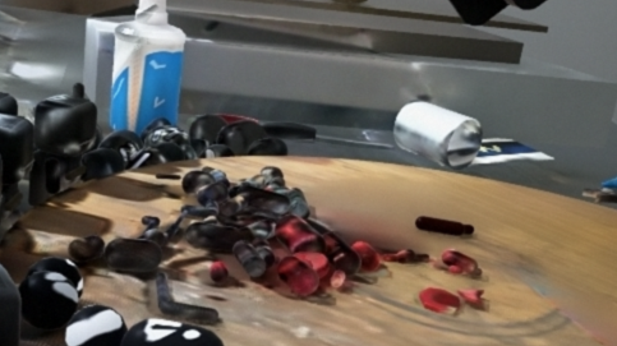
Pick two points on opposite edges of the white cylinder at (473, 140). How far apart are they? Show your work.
Physical size ≈ 3.3 cm
Endpoints: (464, 168), (480, 123)
Size in pixels = √((480 − 464)² + (168 − 123)²) = 48 px
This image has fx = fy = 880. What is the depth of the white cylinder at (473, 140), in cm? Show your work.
Depth = focal length × physical size ÷ size in pixels = 880 × 3.3 ÷ 48 = 60.5 cm
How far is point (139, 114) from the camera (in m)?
0.580
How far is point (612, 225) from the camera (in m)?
0.492
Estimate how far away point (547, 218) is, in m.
0.487
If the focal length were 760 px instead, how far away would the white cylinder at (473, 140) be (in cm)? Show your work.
Depth = focal length × physical size ÷ size in pixels = 760 × 3.3 ÷ 48 = 52.2 cm
